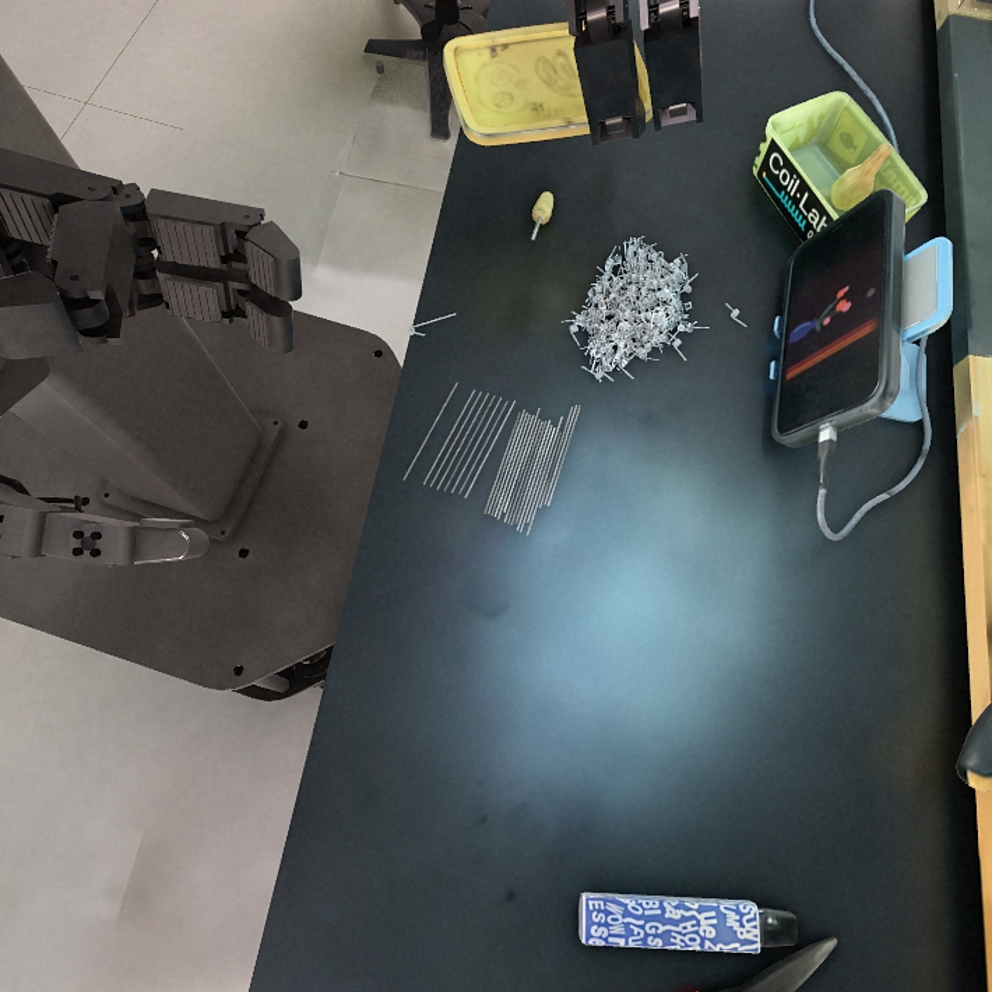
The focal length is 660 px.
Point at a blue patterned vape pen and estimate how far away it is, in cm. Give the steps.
Location: (595, 917)
Edges: (578, 918), (797, 929)
Span in pixels = √((797 - 578)² + (929 - 918)²) = 219 px
Physical span ≈ 10.9 cm
Distance = focal length × physical span / span in pixels = 660 × 10.9 / 219 = 32.8 cm
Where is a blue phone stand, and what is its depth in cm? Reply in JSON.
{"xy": [925, 313], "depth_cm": 35.0}
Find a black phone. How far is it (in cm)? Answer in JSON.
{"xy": [862, 363], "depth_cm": 36.2}
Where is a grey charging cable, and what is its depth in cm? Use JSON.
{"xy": [918, 383], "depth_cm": 42.8}
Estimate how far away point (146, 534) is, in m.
0.286
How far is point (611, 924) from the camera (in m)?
0.325
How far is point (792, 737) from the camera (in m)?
0.366
